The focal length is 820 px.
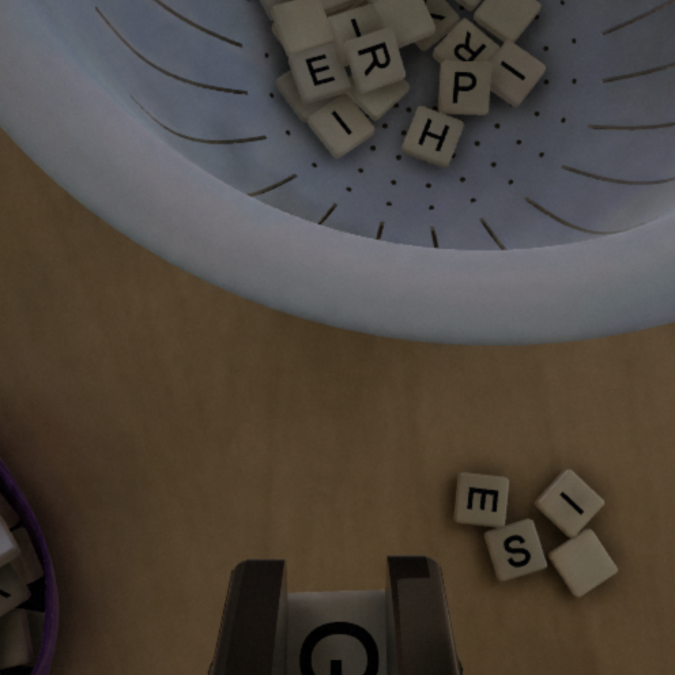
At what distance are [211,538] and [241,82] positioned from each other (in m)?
0.173

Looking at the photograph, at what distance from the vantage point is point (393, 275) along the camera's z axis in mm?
161

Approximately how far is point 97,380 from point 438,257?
19.4cm

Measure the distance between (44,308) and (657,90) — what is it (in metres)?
0.244

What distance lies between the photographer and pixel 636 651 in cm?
30.2

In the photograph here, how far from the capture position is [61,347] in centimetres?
32.0

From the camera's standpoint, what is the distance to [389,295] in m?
0.160

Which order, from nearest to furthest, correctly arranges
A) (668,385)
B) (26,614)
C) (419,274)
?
(419,274) → (26,614) → (668,385)

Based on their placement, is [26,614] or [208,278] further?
[26,614]

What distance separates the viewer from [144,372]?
12.52 inches

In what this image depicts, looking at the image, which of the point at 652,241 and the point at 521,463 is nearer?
the point at 652,241

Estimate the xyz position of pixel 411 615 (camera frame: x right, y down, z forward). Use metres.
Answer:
(0.009, 0.035, 0.101)

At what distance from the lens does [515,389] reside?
1.040 feet

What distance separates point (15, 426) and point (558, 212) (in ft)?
0.718

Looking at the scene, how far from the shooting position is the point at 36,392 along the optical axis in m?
0.317

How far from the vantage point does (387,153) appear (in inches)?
12.56

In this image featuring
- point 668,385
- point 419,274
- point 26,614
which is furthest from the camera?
point 668,385

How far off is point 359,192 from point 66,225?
117 millimetres

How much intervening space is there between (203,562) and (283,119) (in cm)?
17.2

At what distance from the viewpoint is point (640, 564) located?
12.09 inches

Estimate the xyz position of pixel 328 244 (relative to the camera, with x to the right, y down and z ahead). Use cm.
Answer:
(-0.2, -1.8, 16.4)

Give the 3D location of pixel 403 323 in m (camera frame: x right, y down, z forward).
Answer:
(0.013, -0.003, 0.159)

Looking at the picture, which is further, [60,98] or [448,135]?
[448,135]
